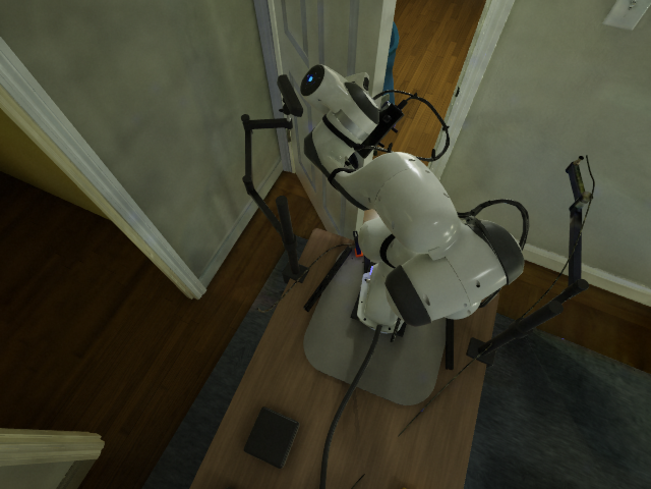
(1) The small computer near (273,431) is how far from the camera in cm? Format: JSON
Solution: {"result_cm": 99.7}
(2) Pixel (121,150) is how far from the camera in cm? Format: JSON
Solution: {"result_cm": 118.0}
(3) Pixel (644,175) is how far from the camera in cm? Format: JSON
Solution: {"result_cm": 141.5}
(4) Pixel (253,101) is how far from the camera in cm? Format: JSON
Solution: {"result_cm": 180.2}
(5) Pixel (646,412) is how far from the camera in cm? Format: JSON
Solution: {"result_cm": 173.9}
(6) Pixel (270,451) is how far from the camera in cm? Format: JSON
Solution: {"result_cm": 97.4}
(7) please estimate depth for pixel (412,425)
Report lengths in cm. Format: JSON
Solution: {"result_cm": 104.9}
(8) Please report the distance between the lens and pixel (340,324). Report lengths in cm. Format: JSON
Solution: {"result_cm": 118.1}
